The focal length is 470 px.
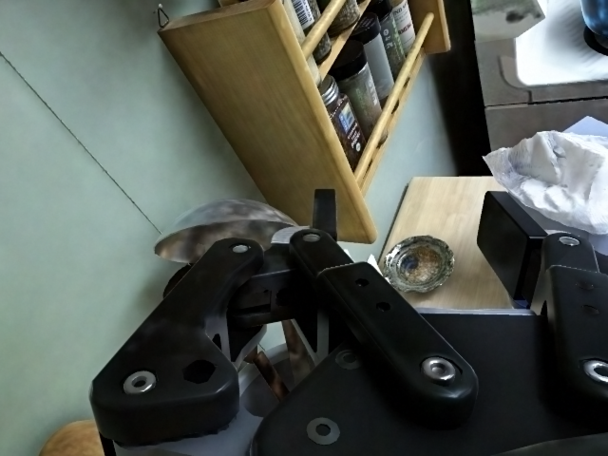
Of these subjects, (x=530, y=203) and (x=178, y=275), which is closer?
(x=178, y=275)

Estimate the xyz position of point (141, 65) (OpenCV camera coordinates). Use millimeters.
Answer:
(-111, -111, 320)

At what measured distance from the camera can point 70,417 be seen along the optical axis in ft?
0.956

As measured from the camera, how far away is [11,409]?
262mm

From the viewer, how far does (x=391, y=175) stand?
70.4 centimetres

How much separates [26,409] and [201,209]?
15.2 cm

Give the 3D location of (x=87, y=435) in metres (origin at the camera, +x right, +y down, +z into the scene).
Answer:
(-0.126, 0.121, 0.273)

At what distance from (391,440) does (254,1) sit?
0.939 ft

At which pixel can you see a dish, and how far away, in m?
(413, 269), 0.632 m

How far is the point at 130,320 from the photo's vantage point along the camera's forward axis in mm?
324

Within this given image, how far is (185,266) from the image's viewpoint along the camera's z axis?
36.4 centimetres

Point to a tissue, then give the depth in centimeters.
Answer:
(566, 190), 45.2 centimeters

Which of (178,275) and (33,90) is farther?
(178,275)

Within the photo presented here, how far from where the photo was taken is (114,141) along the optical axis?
0.306 metres

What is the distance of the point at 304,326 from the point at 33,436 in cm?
23.5

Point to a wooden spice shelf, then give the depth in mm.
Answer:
(293,123), 348 mm

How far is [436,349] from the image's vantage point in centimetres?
7.9

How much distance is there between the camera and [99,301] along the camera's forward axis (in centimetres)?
30.3

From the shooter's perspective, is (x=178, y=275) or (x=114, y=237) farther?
(x=178, y=275)

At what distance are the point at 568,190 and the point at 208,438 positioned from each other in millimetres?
466
